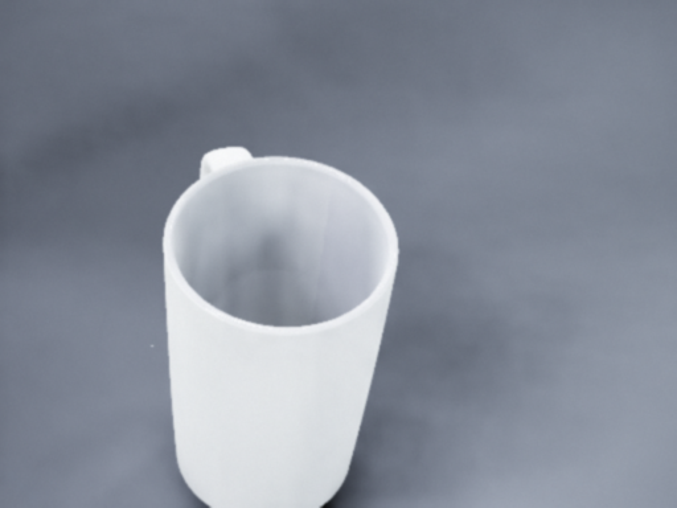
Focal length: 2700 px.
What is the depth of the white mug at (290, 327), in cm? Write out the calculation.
Actual span ≈ 7.8 cm
Edge pixels: (168, 327), (383, 327)
Span in the image = 383 - 168 = 215 px
Distance = focal length * actual span / span in the image = 2700 * 7.8 / 215 = 98.0 cm
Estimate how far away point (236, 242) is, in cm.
102.7
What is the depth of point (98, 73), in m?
1.202
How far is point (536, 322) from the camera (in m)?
1.127
